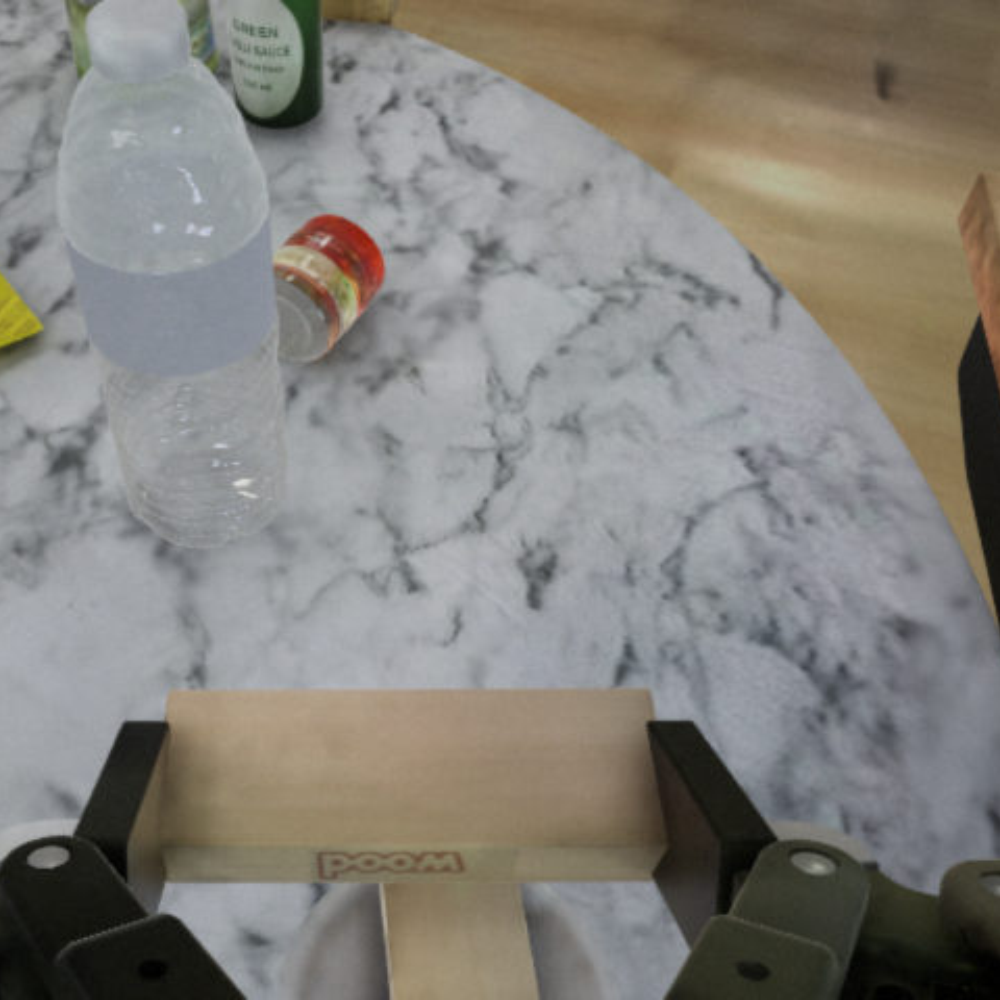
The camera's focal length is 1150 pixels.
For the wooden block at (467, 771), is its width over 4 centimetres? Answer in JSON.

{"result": false}

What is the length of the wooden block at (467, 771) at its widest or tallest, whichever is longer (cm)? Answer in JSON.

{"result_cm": 7.2}

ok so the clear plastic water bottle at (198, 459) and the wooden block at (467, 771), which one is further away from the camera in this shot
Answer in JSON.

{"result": "clear plastic water bottle"}

